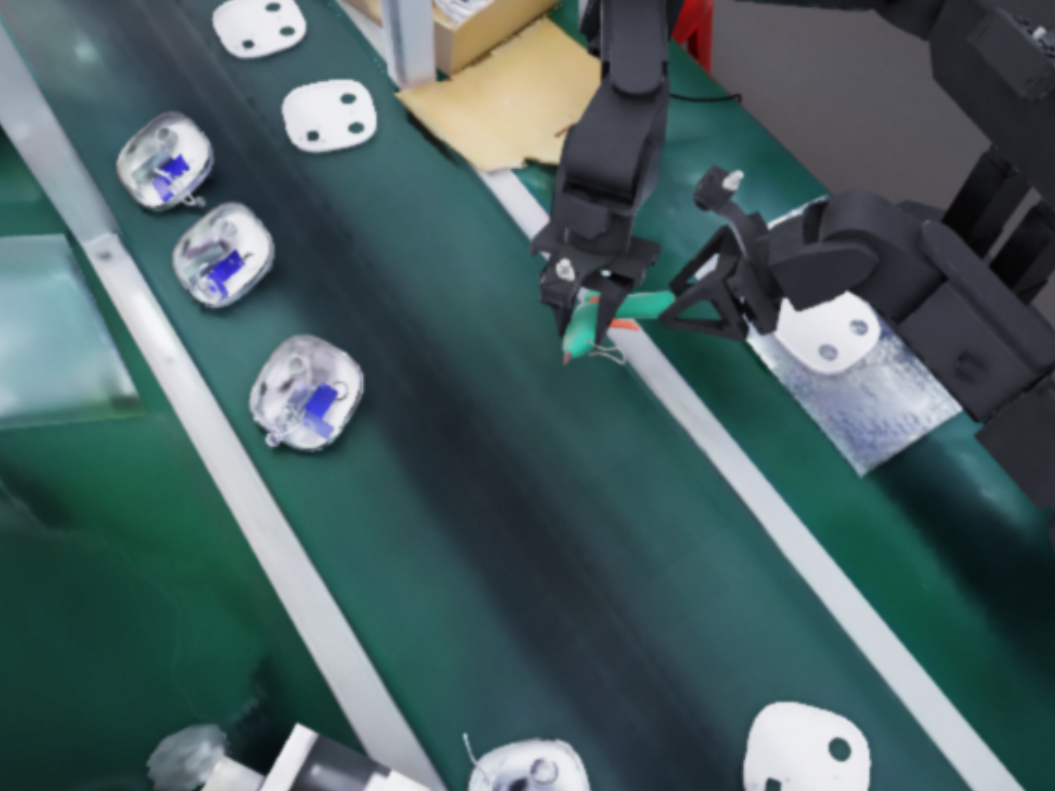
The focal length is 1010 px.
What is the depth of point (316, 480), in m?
1.035
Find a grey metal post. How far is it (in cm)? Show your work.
Position in the image: (405, 45)
Endpoints: (383, 27), (433, 24)
Size in the image = √((433 - 383)² + (27 - 24)²) = 50 px
Physical size ≈ 5.9 cm
Distance from the camera = focal length · physical size / size in the image = 1010 · 5.9 / 50 = 119.2 cm
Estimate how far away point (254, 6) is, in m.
1.348
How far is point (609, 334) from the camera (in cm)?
110.4
